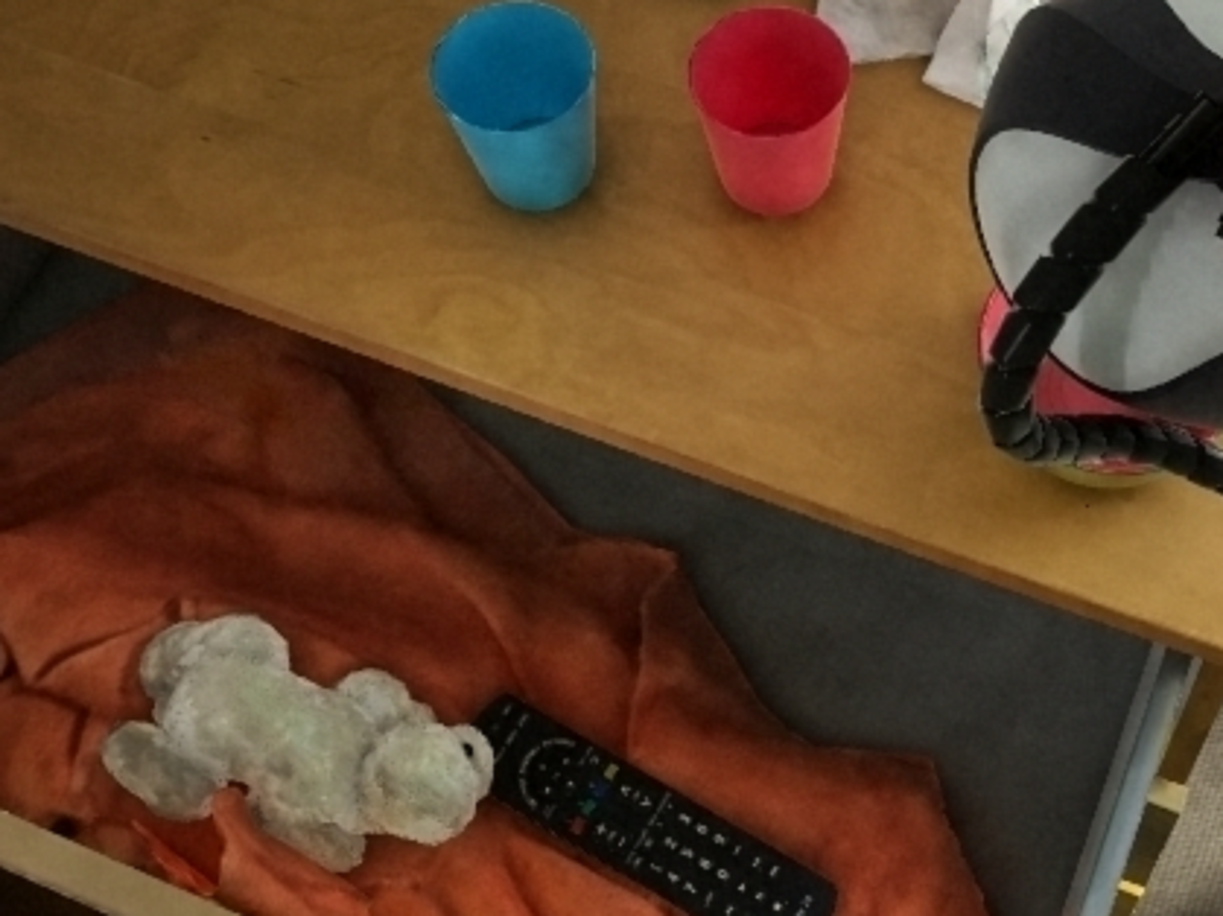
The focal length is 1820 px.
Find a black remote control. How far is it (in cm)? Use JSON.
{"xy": [713, 847], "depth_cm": 93.7}
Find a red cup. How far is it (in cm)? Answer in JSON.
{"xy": [766, 77], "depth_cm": 89.6}
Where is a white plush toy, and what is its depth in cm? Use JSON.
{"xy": [383, 780], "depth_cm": 88.6}
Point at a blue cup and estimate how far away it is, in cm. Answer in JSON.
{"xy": [529, 100], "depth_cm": 91.3}
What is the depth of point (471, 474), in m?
1.067
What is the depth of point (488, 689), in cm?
97.9
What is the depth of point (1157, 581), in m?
0.811
